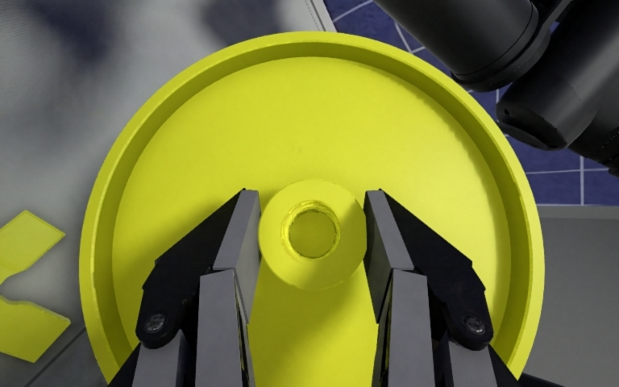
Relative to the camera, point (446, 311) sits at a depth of 61 mm.
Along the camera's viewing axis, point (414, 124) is 132 mm out.
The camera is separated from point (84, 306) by 106 mm.
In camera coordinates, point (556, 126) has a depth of 235 mm.
